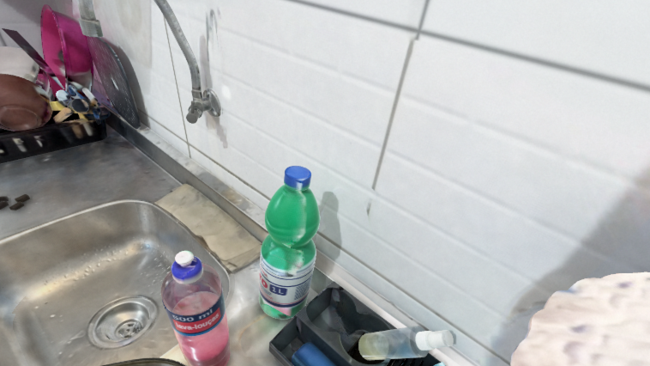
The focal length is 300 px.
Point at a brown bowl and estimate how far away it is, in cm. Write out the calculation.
Pixel: (23, 112)
Opposite edges: (8, 73), (8, 129)
Span in the image = 129 − 73 = 56 px
Physical span ≈ 12.6 cm
Depth = focal length × physical span ÷ span in the image = 300 × 12.6 ÷ 56 = 67.5 cm
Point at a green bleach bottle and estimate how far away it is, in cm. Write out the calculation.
Pixel: (279, 271)
Opposite edges: (260, 249), (316, 256)
Span in the image = √((316 − 260)² + (256 − 249)²) = 56 px
Physical span ≈ 8.5 cm
Depth = focal length × physical span ÷ span in the image = 300 × 8.5 ÷ 56 = 45.5 cm
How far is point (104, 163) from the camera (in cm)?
80.0
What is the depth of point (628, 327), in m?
0.148
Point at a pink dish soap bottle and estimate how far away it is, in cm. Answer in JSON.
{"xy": [207, 337], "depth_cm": 36.1}
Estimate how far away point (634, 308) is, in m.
0.159
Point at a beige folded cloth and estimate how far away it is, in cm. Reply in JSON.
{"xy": [239, 249], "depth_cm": 62.4}
